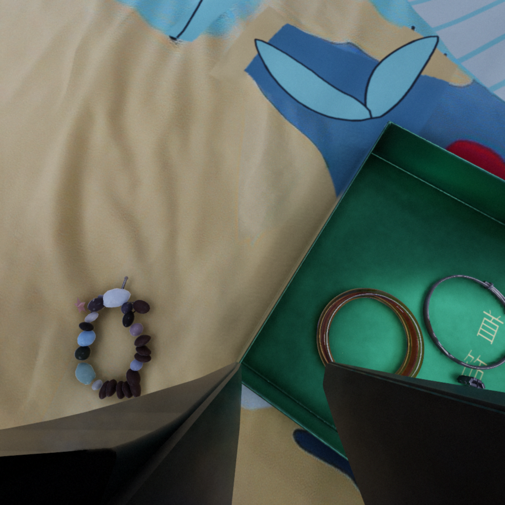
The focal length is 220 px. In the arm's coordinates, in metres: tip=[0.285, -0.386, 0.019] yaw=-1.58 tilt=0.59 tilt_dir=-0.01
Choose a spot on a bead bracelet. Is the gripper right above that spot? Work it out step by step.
Bead bracelet: pixel (81, 352)
Where the gripper would land: (266, 336)
Error right in the image ≈ -0.132 m
Error up in the image ≈ -0.009 m
Image right, in the arm's axes = (cos(yaw), sin(yaw)) = (cos(-1.58), sin(-1.58)) = (-0.009, -1.000)
Image up, in the arm's axes = (-sin(yaw), cos(yaw)) = (1.000, -0.009)
Move = error right × image right + error up × image up = -0.132 × (-0.009, -1.000) + (-0.009) × (1.000, -0.009) = (-0.008, 0.132) m
Goal = tip + move = (0.285, -0.386) + (-0.008, 0.132) = (0.277, -0.254) m
Length of the move = √((-0.008)² + 0.132²) = 0.132 m
Lined up (within 0.02 m)? 0.132 ≥ 0.02, so no
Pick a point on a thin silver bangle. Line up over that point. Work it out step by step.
Thin silver bangle: pixel (486, 286)
Where the gripper would land: (266, 336)
Error right in the image ≈ 0.172 m
Error up in the image ≈ 0.038 m
Image right, in the arm's axes = (cos(yaw), sin(yaw)) = (cos(-1.58), sin(-1.58)) = (-0.009, -1.000)
Image up, in the arm's axes = (-sin(yaw), cos(yaw)) = (1.000, -0.009)
Move = error right × image right + error up × image up = 0.172 × (-0.009, -1.000) + 0.038 × (1.000, -0.009) = (0.036, -0.172) m
Goal = tip + move = (0.285, -0.386) + (0.036, -0.172) = (0.321, -0.558) m
Length of the move = √(0.036² + (-0.172)²) = 0.176 m
Lined up to begin with (within 0.02 m)? 0.176 ≥ 0.02, so no
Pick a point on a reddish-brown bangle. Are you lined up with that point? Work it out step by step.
Reddish-brown bangle: pixel (406, 315)
Where the gripper would land: (266, 336)
Error right in the image ≈ 0.100 m
Error up in the image ≈ 0.017 m
Image right, in the arm's axes = (cos(yaw), sin(yaw)) = (cos(-1.58), sin(-1.58)) = (-0.009, -1.000)
Image up, in the arm's axes = (-sin(yaw), cos(yaw)) = (1.000, -0.009)
Move = error right × image right + error up × image up = 0.100 × (-0.009, -1.000) + 0.017 × (1.000, -0.009) = (0.016, -0.100) m
Goal = tip + move = (0.285, -0.386) + (0.016, -0.100) = (0.301, -0.486) m
Length of the move = √(0.016² + (-0.100)²) = 0.101 m
Lined up (within 0.02 m)? 0.101 ≥ 0.02, so no
